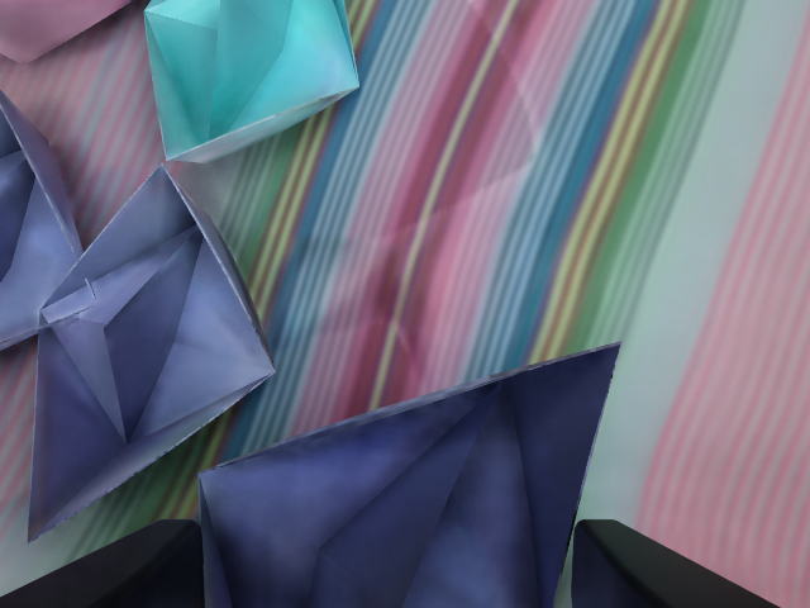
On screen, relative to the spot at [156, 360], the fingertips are lower.
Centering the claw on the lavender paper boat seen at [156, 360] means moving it 1.9 in left and 0.3 in up.
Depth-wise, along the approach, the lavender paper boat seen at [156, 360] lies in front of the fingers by 2.4 in.
